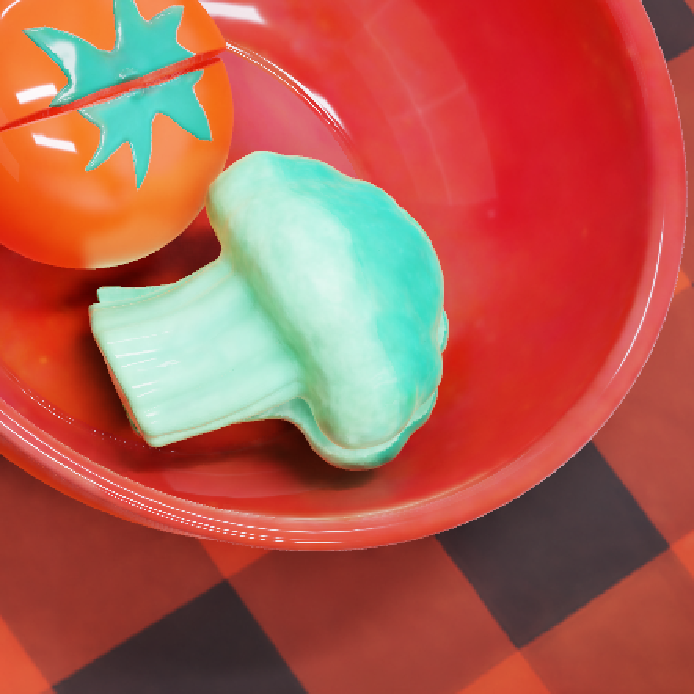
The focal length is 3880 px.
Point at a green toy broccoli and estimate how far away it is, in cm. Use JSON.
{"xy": [314, 266], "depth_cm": 66.8}
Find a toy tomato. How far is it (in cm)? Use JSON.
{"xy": [94, 77], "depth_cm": 67.4}
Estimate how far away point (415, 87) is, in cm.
73.8
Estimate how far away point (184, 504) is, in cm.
63.9
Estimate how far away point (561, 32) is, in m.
0.718
